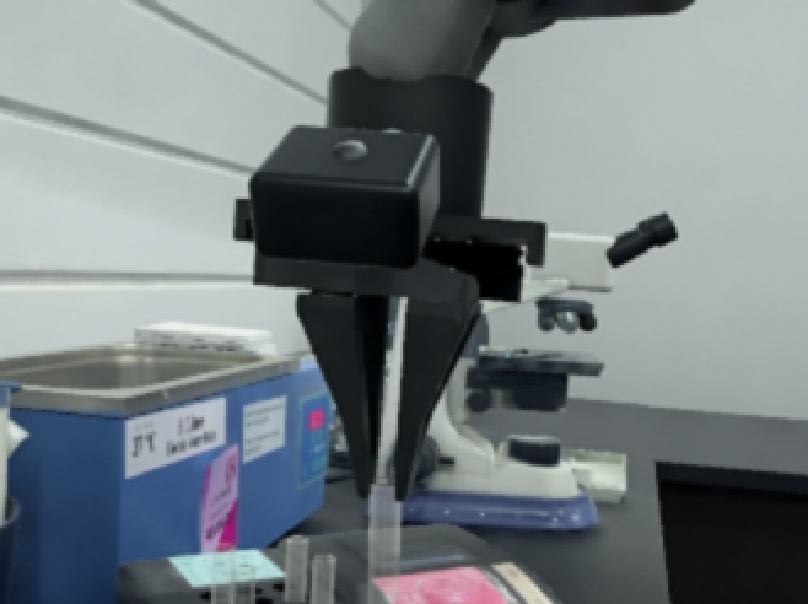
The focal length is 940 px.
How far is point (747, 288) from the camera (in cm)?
214.1
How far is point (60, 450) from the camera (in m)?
0.63
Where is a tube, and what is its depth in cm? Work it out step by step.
Position in the image: (295, 570)
Opposite edges: (295, 535), (295, 601)
Size in the image = 601 − 535 = 66 px
Actual size ≈ 3.7 cm
Distance = focal length × actual size / size in the image = 940 × 3.7 / 66 = 52.7 cm
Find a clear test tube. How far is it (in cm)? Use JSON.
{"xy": [241, 580], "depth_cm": 46.7}
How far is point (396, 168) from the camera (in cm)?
23.1
